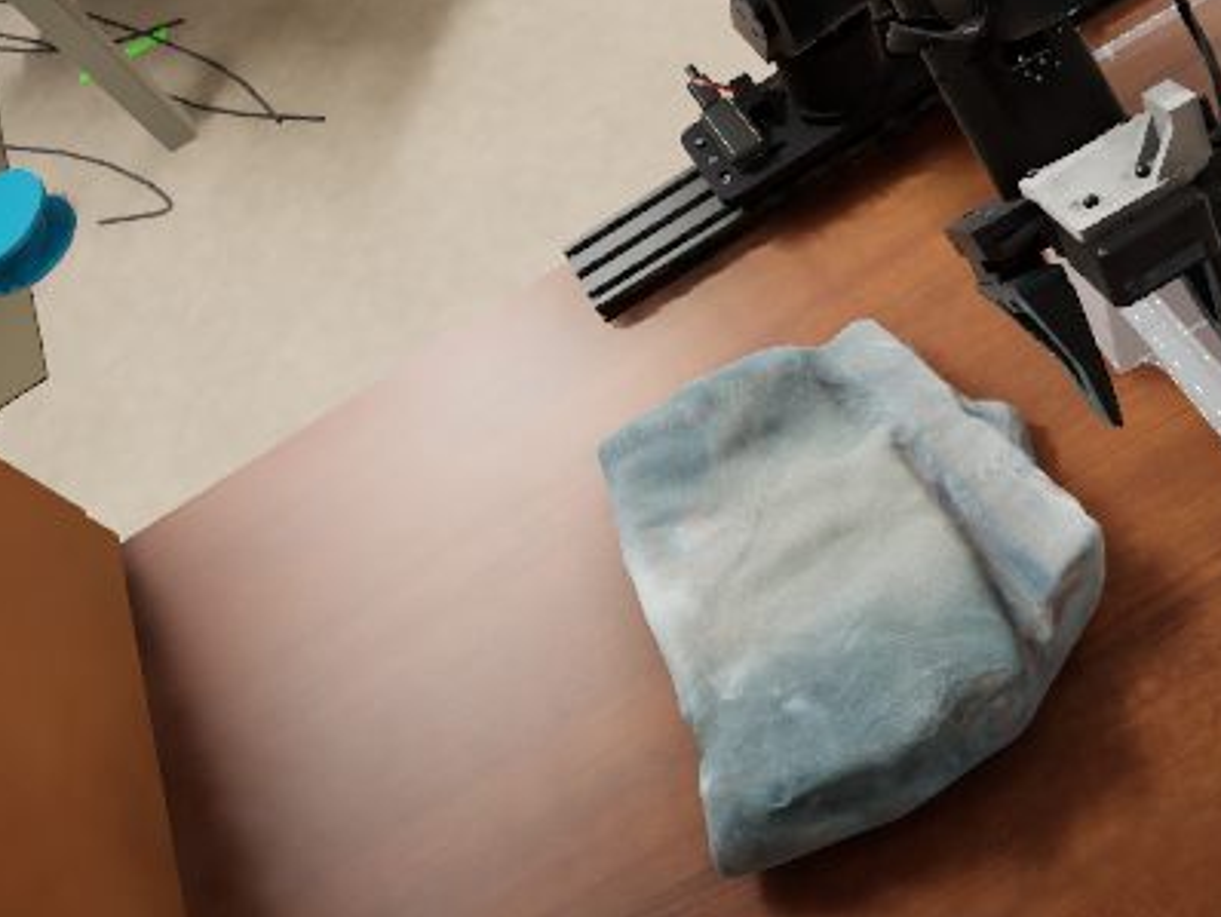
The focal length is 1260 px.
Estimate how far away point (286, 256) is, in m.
2.03
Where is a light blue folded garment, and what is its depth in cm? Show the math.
Pixel: (780, 525)
Edge pixels: (801, 347), (937, 794)
Span in pixels = √((937 − 801)² + (794 − 347)²) = 467 px
True span ≈ 23.9 cm
Distance = focal length × true span ÷ span in pixels = 1260 × 23.9 ÷ 467 = 64.5 cm
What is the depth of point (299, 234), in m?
2.05
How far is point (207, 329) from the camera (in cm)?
200.9
